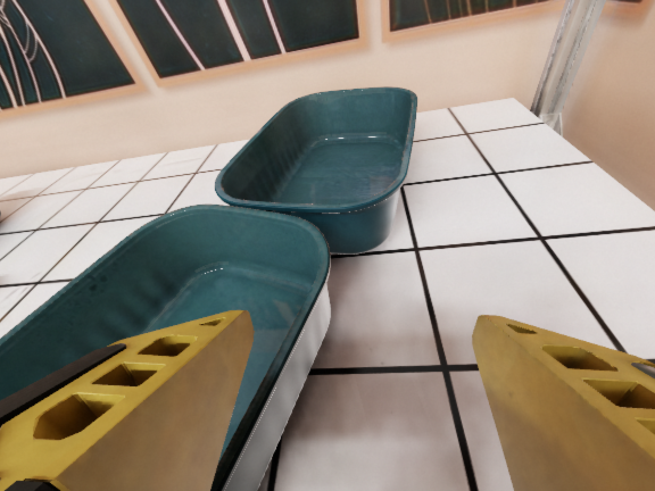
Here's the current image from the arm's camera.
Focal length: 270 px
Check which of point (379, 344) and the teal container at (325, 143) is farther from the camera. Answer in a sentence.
The teal container at (325, 143) is deeper.
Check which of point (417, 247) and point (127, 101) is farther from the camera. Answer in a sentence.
Point (127, 101) is deeper.
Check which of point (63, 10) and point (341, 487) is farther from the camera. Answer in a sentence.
Point (63, 10) is deeper.
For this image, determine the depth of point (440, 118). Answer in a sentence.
That's 398 mm.
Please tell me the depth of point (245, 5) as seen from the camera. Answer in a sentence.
I'd say 355 mm.
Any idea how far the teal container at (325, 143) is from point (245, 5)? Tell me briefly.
Close to 200 mm.
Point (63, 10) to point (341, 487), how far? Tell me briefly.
About 616 mm.
